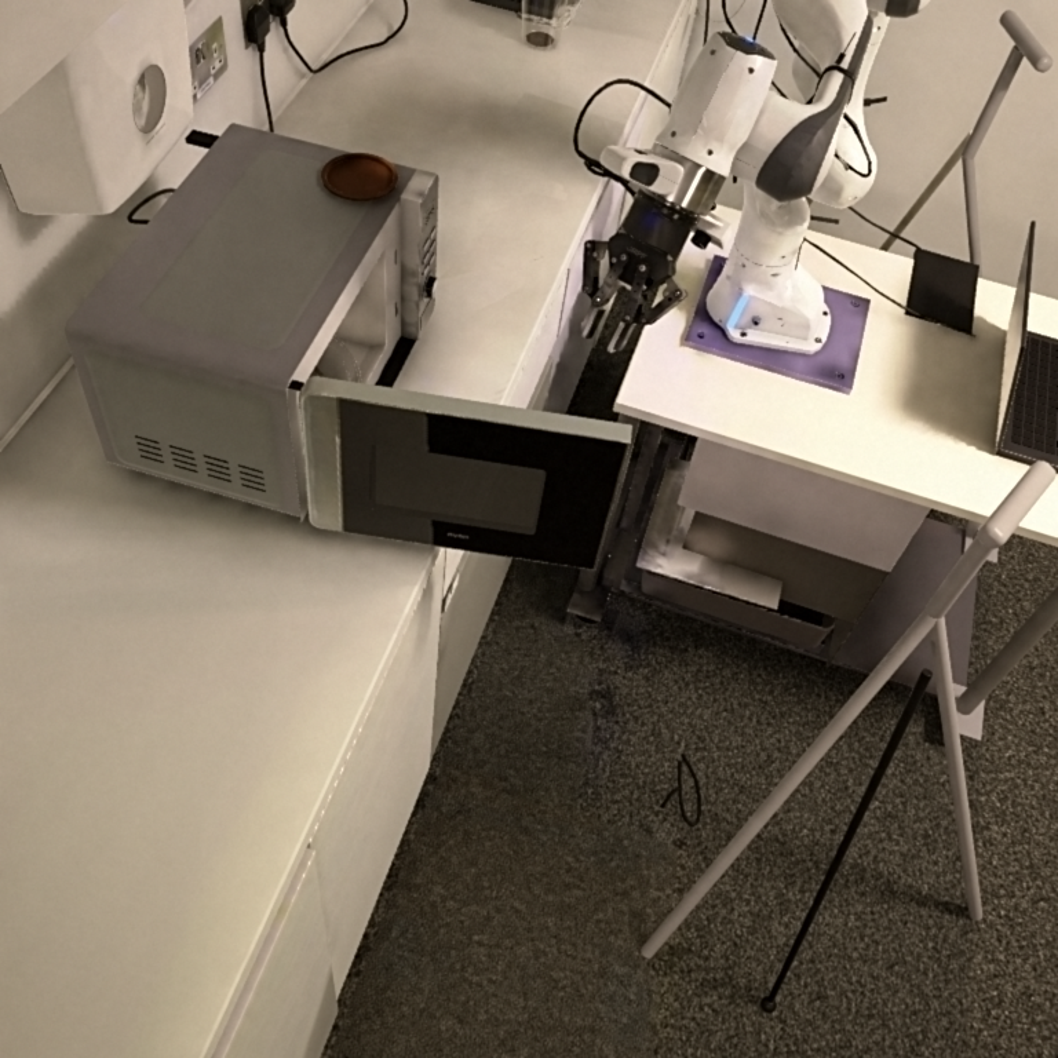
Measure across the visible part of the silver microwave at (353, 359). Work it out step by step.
True size ≈ 48.6 cm
Edge pixels: (312, 524), (402, 165)
Size in the image = √((402 − 312)² + (524 − 165)²) = 370 px
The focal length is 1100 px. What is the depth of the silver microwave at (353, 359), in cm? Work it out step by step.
Depth = focal length × true size ÷ size in the image = 1100 × 48.6 ÷ 370 = 144.5 cm
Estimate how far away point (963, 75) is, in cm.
259.8
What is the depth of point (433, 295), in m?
1.55
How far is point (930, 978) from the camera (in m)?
2.03
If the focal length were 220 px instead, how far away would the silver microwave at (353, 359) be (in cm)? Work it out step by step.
Depth = focal length × true size ÷ size in the image = 220 × 48.6 ÷ 370 = 28.9 cm
